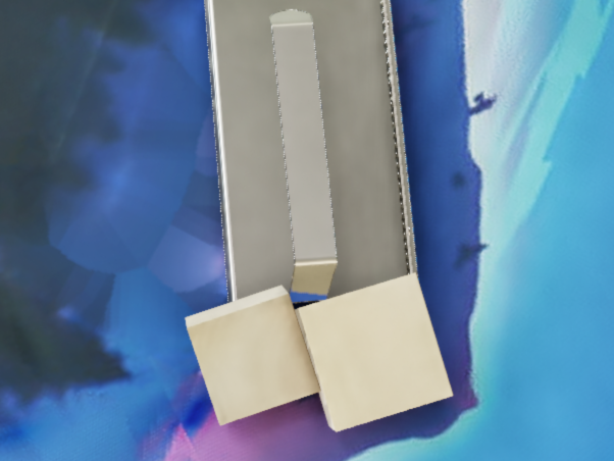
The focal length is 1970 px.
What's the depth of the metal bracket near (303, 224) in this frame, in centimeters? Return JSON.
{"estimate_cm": 91.8}
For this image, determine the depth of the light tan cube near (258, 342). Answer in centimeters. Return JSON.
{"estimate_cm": 93.2}
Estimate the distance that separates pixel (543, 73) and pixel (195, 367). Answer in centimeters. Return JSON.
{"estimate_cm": 23.5}
